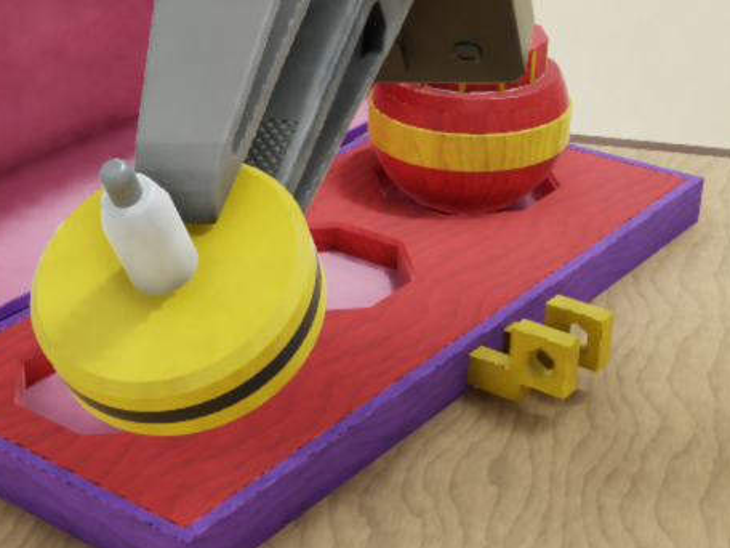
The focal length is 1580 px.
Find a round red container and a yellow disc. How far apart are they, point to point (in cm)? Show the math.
Round red container: at (501, 153), depth ≈ 48.6 cm
Yellow disc: at (116, 335), depth ≈ 19.5 cm
Difference across the image ≈ 12.5 cm
Depth difference = 48.6 - 19.5 = 29.1 cm
Straight-line distance = √(difference across the image² + depth difference²) = √(12.5² + 29.1²) = 31.7 cm
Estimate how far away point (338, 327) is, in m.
0.438
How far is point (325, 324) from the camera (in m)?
0.440
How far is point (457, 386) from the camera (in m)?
0.430
